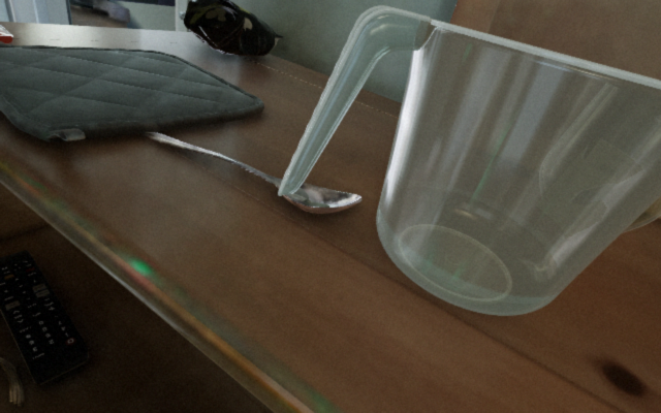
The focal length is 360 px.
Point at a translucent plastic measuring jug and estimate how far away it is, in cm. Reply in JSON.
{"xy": [481, 116], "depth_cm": 13.2}
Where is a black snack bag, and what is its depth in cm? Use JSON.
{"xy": [223, 24], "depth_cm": 63.6}
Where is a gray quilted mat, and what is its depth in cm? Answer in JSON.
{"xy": [104, 95], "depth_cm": 29.0}
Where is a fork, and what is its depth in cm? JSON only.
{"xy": [7, 367], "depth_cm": 31.8}
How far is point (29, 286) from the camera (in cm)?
37.3
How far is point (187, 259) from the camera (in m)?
0.173
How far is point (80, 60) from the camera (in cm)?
35.2
